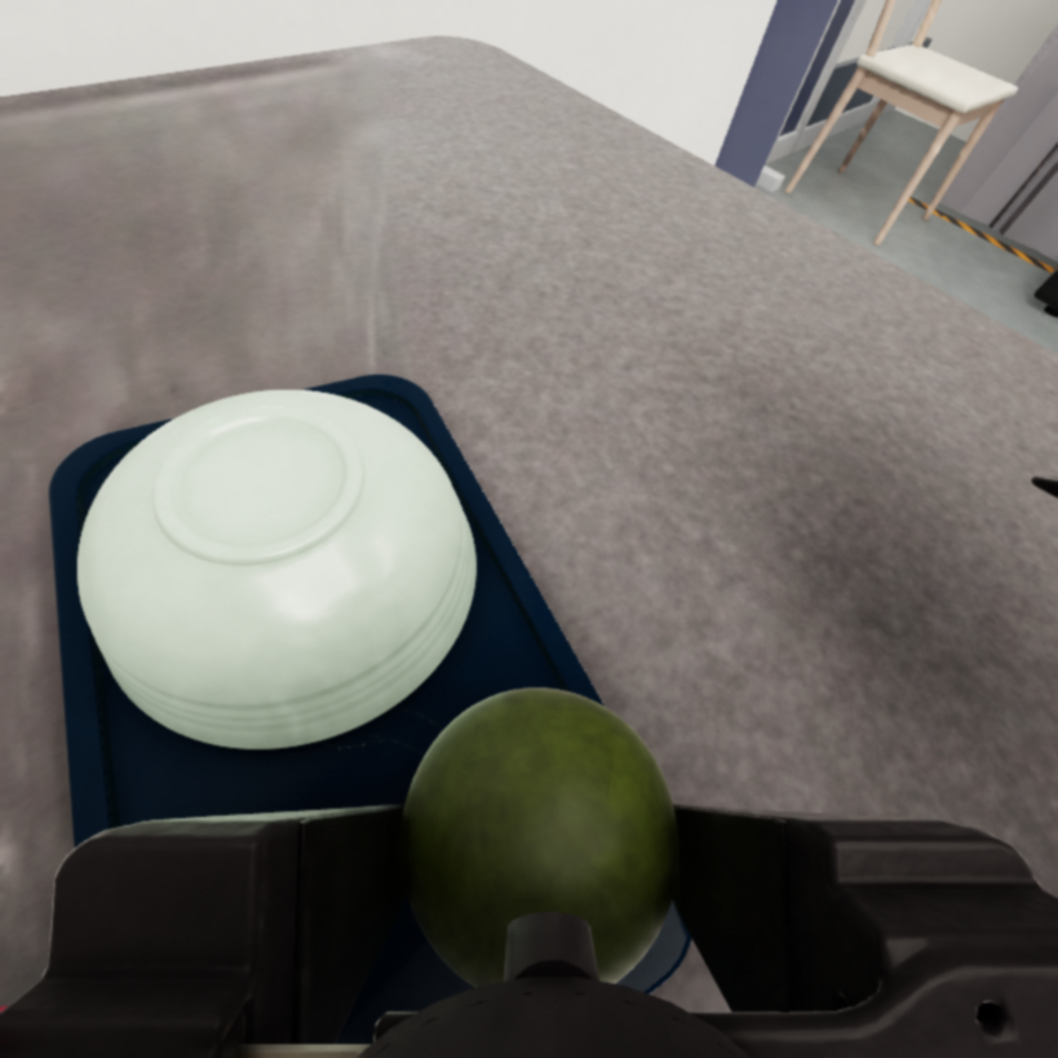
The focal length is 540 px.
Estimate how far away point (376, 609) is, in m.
0.162
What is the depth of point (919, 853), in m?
0.075
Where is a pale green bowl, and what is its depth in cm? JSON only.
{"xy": [226, 533], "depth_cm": 15.5}
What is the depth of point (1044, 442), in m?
0.332
